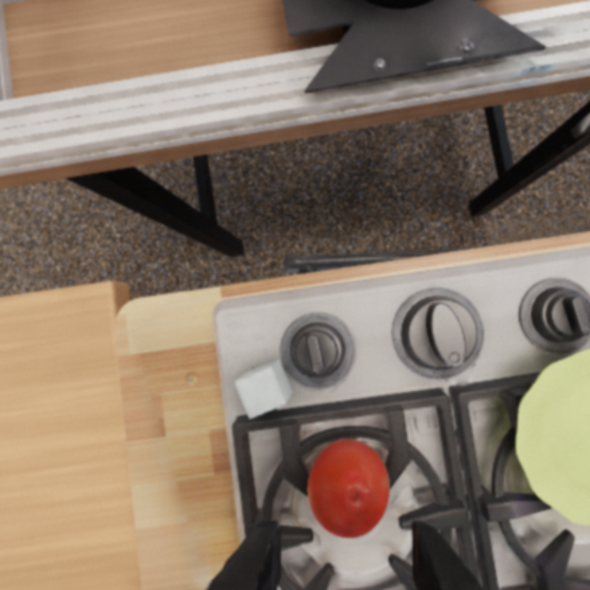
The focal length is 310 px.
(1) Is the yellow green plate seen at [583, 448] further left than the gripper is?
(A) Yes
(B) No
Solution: (B)
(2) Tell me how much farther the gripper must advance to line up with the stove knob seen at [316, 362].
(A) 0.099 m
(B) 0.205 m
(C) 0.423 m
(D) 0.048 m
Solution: (D)
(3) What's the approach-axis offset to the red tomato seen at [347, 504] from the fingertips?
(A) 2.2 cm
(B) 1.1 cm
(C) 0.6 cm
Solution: (A)
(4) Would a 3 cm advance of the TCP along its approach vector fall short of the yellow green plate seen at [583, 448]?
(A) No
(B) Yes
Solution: (B)
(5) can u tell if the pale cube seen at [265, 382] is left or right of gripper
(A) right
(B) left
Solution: (B)
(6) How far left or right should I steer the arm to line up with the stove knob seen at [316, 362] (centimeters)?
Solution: Left: 1.6 cm
